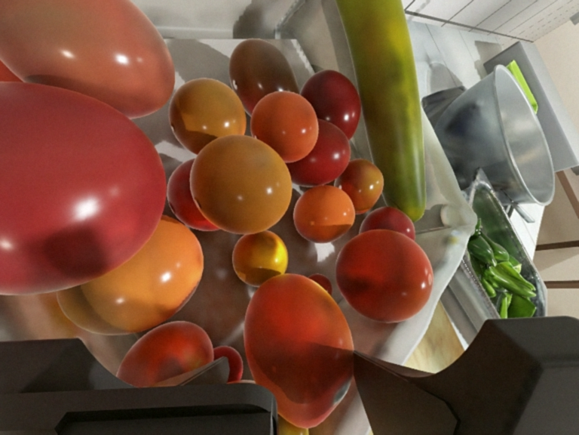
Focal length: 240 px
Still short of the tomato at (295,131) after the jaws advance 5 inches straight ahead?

No

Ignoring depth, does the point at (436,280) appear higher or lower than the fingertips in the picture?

Higher

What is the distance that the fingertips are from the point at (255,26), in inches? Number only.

15.4

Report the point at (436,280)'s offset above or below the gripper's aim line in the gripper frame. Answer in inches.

down by 0.5

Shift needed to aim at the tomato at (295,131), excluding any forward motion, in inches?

right by 0.2; up by 5.1

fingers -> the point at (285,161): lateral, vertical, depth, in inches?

left by 0.0; up by 4.2; forward by 3.7

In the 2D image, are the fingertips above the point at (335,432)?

Yes

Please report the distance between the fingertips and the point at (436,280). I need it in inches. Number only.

6.9

